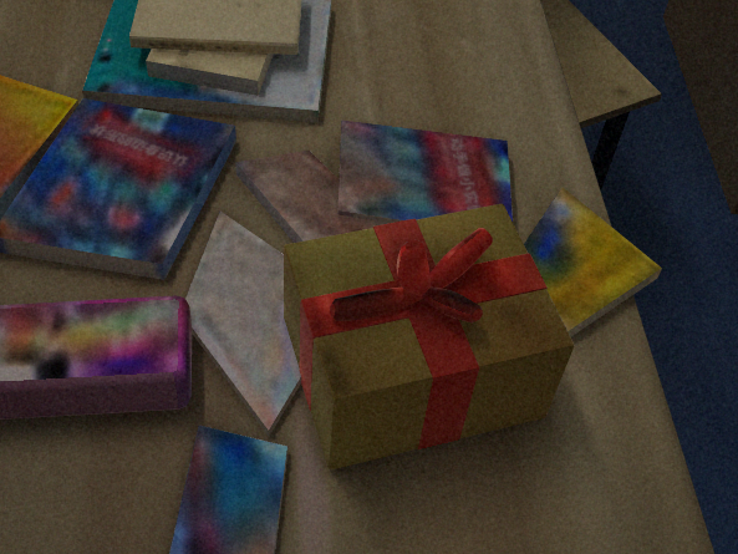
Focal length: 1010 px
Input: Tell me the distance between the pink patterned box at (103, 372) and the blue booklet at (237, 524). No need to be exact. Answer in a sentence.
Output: As the crow flies, the pink patterned box at (103, 372) to the blue booklet at (237, 524) is 17 centimetres.
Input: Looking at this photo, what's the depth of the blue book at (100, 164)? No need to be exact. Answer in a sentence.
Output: The z-distance from the camera to the blue book at (100, 164) is 103 centimetres.
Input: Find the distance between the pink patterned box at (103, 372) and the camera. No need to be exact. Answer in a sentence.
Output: The distance between the lens and the pink patterned box at (103, 372) is 84 centimetres.
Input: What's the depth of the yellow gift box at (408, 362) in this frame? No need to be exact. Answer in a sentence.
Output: The yellow gift box at (408, 362) lies at roughly 80 centimetres from the camera.
